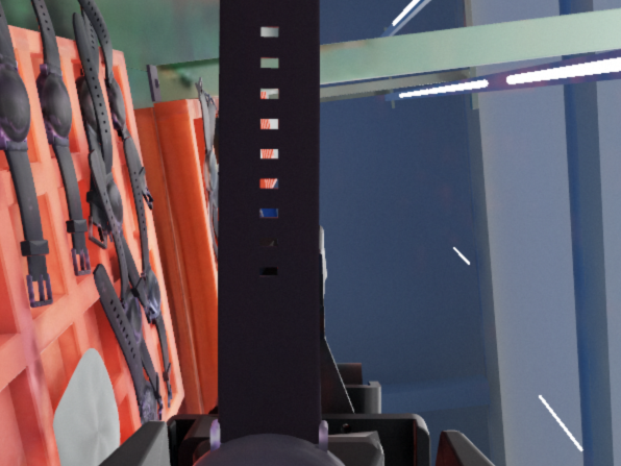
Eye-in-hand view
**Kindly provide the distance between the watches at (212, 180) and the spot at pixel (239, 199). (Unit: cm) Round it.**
60 cm

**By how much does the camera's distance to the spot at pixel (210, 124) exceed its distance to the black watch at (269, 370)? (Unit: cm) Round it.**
63 cm

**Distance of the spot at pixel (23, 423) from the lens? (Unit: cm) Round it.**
37 cm

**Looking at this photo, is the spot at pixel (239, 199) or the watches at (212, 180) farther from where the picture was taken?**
The watches at (212, 180)

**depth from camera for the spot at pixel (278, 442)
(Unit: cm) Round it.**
15 cm

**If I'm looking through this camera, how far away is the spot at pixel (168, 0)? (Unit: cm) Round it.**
101 cm

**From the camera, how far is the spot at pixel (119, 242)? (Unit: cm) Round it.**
51 cm

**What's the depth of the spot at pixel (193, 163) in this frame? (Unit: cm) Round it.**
71 cm

